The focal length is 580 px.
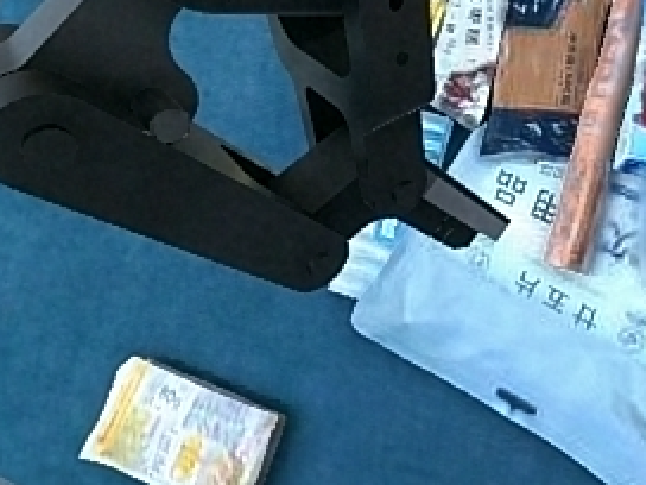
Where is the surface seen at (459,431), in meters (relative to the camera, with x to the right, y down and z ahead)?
(0.095, 0.123, 0.410)

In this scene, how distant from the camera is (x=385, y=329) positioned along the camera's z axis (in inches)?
16.32

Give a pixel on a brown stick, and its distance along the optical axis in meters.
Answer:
(611, 98), 0.345 meters

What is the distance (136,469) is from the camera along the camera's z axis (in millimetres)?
472

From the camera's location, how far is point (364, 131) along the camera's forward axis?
0.310 feet

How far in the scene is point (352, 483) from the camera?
0.44 meters

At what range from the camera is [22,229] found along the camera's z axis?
56.0cm

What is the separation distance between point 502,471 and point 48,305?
365 mm

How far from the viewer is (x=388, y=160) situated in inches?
4.02

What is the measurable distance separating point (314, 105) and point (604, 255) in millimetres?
314

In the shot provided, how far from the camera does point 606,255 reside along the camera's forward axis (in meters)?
0.36

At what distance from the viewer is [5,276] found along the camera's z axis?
1.837ft

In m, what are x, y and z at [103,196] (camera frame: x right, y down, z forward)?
(-0.025, -0.007, 0.081)
